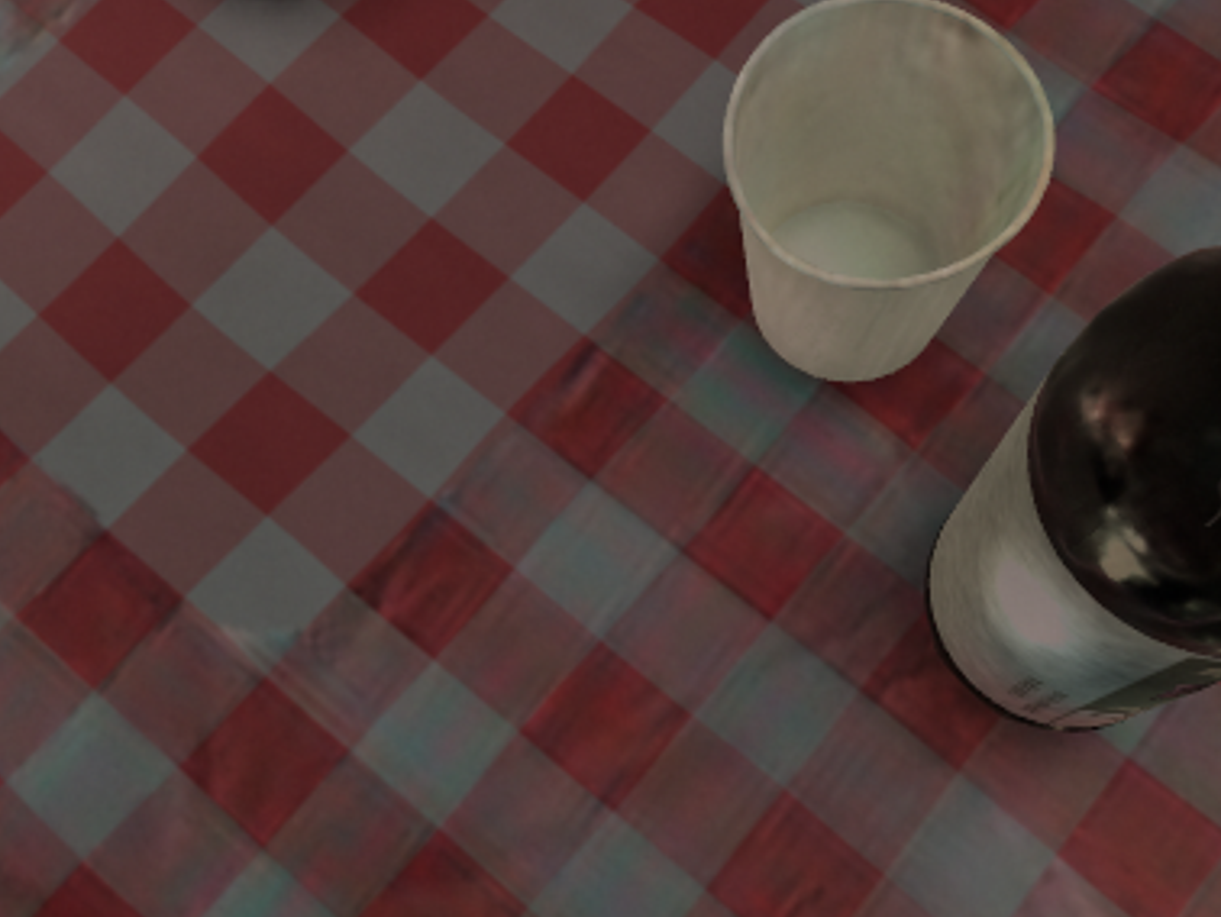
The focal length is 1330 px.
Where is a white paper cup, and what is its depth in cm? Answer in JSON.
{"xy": [864, 221], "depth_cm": 37.3}
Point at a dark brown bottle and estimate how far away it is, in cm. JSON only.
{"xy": [1148, 440], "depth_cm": 19.5}
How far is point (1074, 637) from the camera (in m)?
0.242
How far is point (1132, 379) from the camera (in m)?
0.199
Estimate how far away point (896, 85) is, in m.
0.328
